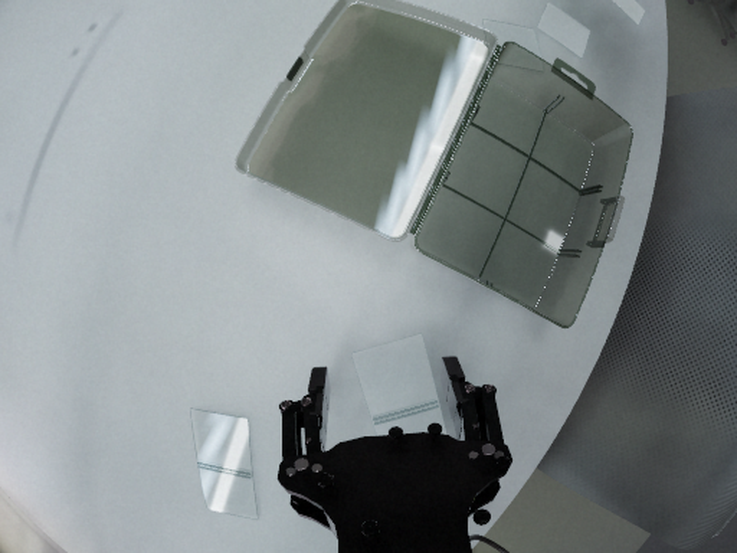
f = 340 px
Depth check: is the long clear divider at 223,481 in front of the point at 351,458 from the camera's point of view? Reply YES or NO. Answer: NO
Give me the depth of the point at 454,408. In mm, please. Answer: 148 mm
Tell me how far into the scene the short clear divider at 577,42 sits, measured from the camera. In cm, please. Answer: 21.8 cm
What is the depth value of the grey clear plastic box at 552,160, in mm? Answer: 224 mm
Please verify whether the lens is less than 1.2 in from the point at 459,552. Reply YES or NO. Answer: NO
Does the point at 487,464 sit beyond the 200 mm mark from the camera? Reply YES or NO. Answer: NO
